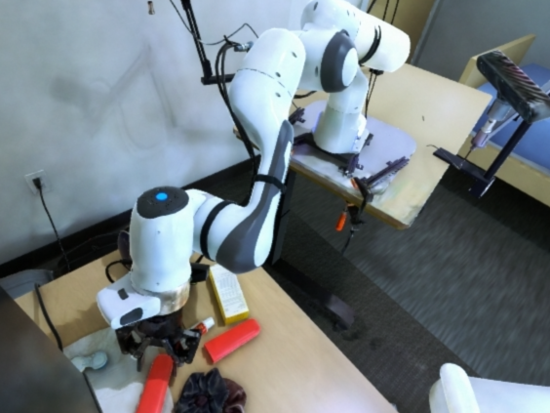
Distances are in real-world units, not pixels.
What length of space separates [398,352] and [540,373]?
0.65m

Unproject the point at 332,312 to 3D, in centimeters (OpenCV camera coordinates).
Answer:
(25.7, 47.7, 154.7)

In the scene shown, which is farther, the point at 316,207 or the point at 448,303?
the point at 316,207

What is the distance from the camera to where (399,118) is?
1.44 metres

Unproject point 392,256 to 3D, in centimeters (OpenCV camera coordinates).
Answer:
(65.9, 27.8, 192.0)

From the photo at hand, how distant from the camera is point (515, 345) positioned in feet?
5.35

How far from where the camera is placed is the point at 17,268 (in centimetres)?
155.3

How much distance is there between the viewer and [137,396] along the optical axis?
61.9 cm

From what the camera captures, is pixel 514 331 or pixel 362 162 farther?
pixel 514 331

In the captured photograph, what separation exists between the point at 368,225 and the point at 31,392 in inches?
77.34

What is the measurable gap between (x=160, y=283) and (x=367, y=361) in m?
1.28

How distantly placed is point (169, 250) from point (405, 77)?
1.69m

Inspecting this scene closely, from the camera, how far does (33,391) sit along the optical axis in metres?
0.25

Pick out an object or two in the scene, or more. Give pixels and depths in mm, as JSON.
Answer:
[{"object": "red case", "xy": [162, 373], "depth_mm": 635}]

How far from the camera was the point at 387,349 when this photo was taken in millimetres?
1541

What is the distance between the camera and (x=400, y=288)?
177.6 cm

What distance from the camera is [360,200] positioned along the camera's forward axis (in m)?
1.05

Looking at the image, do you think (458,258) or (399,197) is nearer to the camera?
(399,197)
